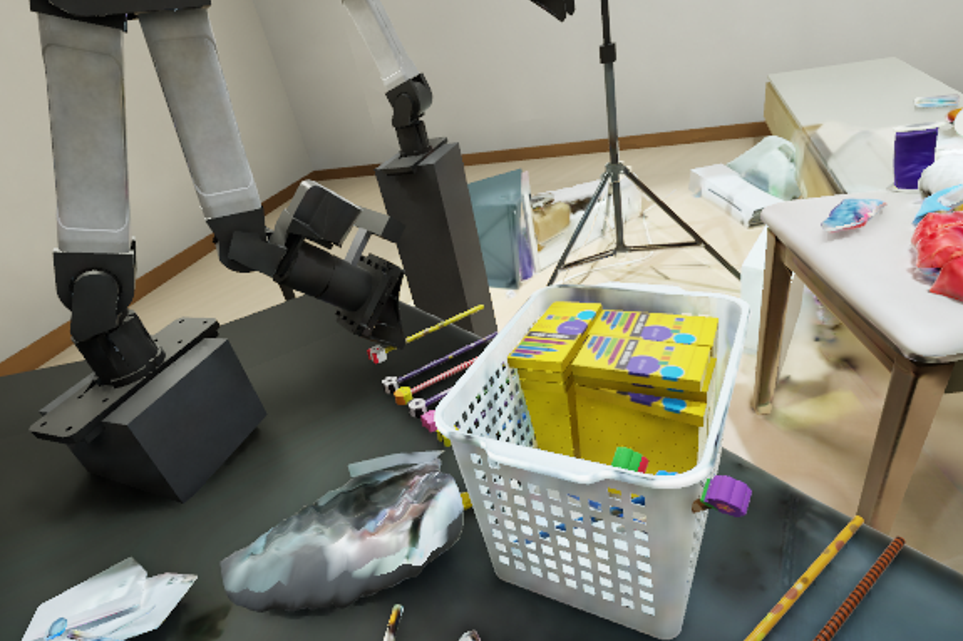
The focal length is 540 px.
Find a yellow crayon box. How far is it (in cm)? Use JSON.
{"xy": [709, 332], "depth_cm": 45.9}
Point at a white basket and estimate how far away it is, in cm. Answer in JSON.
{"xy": [605, 574], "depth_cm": 37.5}
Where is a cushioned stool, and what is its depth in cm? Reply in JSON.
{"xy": [947, 355], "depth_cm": 57.3}
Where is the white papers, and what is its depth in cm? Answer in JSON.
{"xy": [114, 596], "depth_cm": 43.1}
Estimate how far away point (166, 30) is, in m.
0.461
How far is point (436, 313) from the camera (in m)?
1.286
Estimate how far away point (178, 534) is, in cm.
52.6
